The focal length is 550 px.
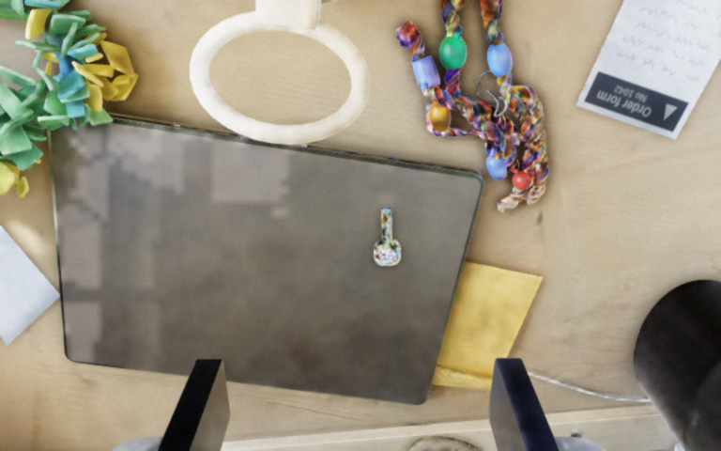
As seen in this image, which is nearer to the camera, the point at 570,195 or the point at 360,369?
the point at 570,195

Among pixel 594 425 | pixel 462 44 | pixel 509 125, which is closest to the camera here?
pixel 462 44

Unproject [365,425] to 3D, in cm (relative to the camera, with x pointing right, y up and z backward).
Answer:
(0.6, -21.3, -58.6)

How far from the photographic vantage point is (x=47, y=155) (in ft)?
1.521

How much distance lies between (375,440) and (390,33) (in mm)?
403

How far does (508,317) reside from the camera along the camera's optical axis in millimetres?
522

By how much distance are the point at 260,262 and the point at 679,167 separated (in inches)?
14.52

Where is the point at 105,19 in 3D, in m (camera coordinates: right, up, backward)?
(-0.195, 0.157, -0.419)

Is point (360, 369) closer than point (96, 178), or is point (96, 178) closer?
point (96, 178)

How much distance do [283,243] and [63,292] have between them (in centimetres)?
20.8

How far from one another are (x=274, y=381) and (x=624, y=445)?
373mm

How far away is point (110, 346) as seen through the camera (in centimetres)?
52.1

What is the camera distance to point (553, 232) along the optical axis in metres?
0.492

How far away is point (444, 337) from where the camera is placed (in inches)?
20.96

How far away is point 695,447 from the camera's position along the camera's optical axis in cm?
44.6

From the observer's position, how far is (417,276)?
49.0 cm

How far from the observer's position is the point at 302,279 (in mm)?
491

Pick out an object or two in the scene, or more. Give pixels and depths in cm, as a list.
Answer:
- dark grey laptop [177, 207]: 46.3 cm
- patterned key [383, 253]: 47.6 cm
